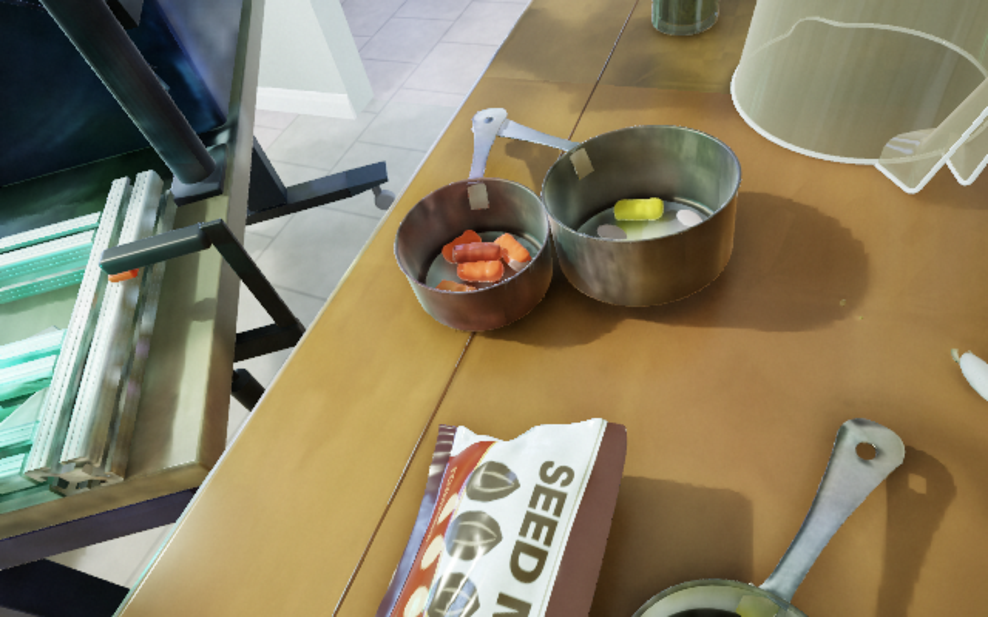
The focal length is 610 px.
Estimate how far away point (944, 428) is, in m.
0.218
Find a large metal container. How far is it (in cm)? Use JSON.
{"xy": [638, 171], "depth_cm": 30.3}
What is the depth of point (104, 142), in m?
0.594
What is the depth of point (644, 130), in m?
0.286
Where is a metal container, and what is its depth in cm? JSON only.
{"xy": [843, 472], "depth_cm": 19.6}
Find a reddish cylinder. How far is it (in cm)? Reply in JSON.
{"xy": [466, 250], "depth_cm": 29.2}
